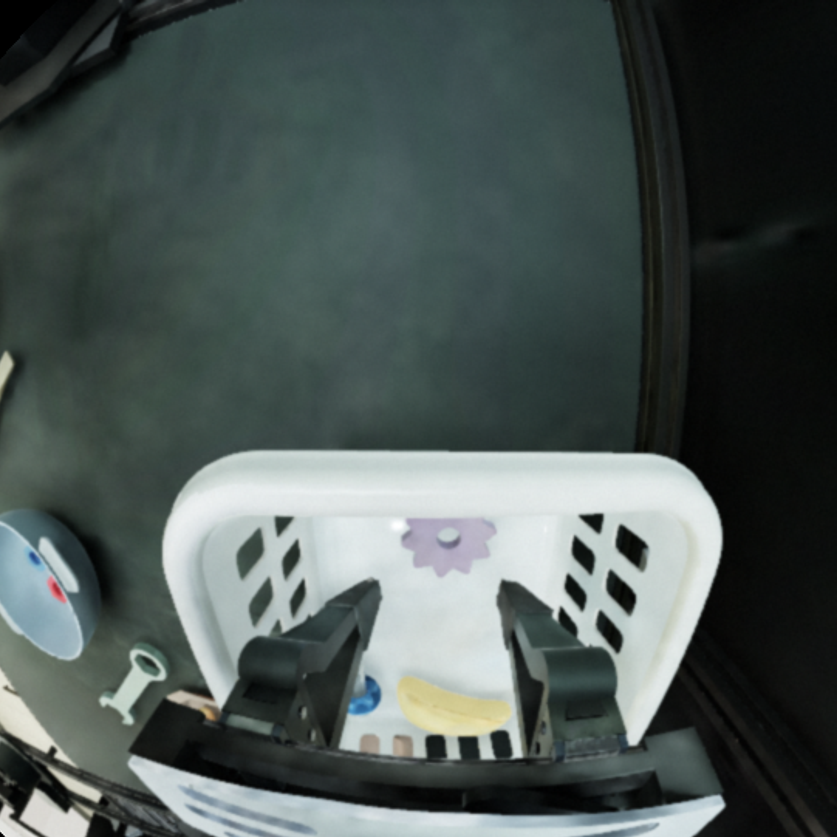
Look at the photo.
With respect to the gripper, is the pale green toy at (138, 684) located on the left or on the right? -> Hmm, left.
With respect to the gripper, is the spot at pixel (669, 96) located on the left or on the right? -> Hmm, right.
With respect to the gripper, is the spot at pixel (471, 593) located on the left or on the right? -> Hmm, right.
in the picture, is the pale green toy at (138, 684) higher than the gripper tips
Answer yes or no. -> No.
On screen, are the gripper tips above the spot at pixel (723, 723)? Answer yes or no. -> Yes.
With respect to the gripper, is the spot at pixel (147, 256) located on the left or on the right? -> Hmm, left.
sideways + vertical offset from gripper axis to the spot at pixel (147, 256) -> You'd move 6.7 inches to the left and 6.6 inches up.
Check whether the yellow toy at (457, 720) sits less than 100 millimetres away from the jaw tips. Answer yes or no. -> No
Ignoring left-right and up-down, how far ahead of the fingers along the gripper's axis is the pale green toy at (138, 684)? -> The pale green toy at (138, 684): 1.4 inches.
